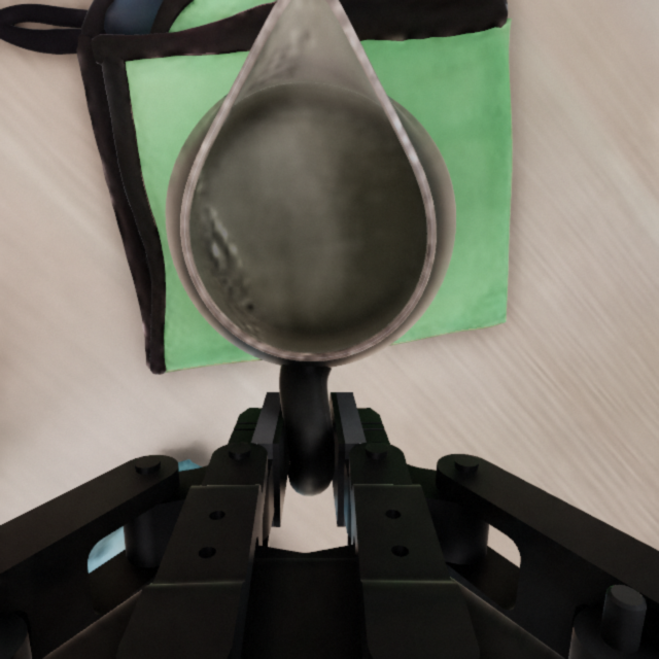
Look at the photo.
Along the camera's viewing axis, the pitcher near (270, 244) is 18.5 centimeters out.
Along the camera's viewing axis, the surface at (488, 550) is 11.2 centimeters out.
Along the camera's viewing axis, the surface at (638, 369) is 25.1 centimeters out.
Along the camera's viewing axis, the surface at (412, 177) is 17.9 centimeters out.
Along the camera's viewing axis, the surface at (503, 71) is 20.7 centimeters out.
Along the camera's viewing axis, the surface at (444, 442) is 25.5 centimeters out.
